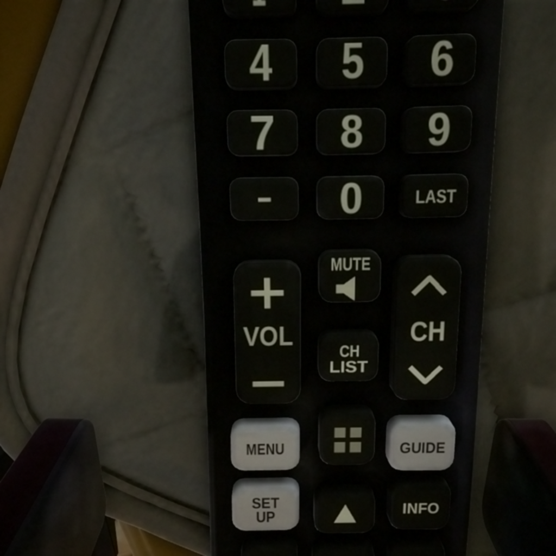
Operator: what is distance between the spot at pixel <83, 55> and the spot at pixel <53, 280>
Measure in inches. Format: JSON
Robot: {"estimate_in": 1.6}
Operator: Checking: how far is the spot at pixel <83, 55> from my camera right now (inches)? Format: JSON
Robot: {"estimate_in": 3.6}
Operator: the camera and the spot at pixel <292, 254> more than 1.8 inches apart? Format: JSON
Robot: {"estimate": true}
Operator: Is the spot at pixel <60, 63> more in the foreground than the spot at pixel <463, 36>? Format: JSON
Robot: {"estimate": false}
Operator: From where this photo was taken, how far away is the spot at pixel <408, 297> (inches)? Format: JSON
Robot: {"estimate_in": 2.9}
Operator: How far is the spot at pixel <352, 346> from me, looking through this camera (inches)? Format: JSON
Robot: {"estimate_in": 2.9}
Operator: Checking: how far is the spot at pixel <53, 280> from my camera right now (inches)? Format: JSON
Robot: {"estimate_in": 3.9}
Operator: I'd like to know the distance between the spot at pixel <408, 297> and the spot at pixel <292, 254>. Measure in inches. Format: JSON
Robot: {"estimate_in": 0.7}
